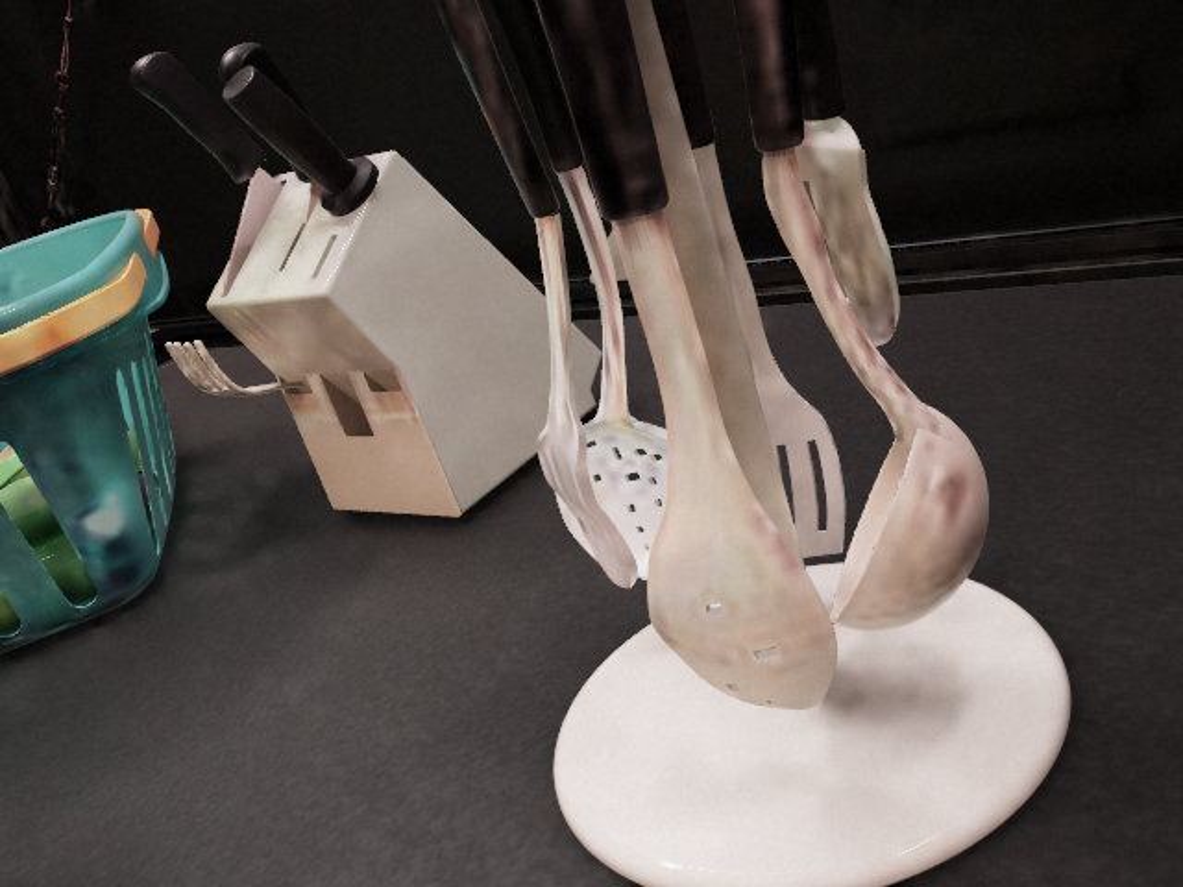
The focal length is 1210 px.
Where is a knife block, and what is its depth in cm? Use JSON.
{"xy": [394, 368], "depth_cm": 42.8}
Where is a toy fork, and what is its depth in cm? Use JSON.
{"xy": [204, 377], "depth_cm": 44.1}
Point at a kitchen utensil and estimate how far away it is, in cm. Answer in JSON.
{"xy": [474, 54], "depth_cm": 23.1}
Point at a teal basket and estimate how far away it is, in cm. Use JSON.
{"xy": [60, 302], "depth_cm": 41.4}
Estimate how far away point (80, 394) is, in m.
0.436
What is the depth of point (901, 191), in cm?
54.2
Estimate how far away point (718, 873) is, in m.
0.245
